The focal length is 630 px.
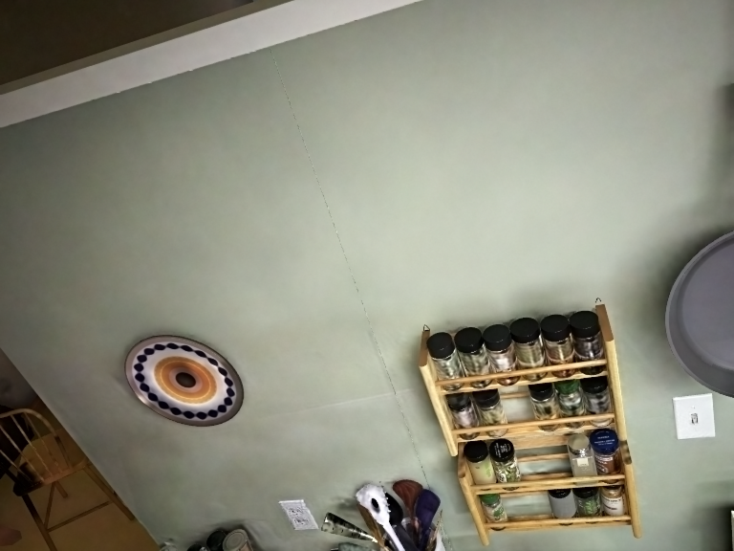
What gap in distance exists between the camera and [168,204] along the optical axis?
3.595ft

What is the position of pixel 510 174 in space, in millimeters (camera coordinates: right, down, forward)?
(220, -155, 964)

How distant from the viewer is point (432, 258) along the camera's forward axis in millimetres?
1072

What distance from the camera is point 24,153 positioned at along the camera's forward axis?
42.70 inches

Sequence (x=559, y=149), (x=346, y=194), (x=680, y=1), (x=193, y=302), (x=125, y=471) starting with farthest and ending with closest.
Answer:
(x=125, y=471), (x=193, y=302), (x=346, y=194), (x=559, y=149), (x=680, y=1)

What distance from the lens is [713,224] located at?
3.150 feet

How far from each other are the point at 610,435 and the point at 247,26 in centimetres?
95.0

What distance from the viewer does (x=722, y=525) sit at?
134.4 centimetres

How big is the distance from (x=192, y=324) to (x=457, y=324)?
1.713 feet

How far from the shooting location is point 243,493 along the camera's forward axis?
1.549 metres

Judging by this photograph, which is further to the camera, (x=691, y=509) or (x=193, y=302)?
(x=691, y=509)

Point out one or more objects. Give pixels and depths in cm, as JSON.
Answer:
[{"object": "wooden spice shelf", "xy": [537, 521], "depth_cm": 129.6}, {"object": "navy spoon", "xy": [423, 510], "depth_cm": 143.8}, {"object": "slotted metal utensil", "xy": [336, 523], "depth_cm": 146.0}]

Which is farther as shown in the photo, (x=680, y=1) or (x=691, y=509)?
(x=691, y=509)

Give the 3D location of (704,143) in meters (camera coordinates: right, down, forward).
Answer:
(0.480, -0.187, 0.894)

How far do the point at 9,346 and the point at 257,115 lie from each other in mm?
838

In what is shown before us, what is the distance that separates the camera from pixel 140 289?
48.01 inches

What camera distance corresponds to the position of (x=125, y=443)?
1.510m

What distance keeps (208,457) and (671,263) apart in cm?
108.6
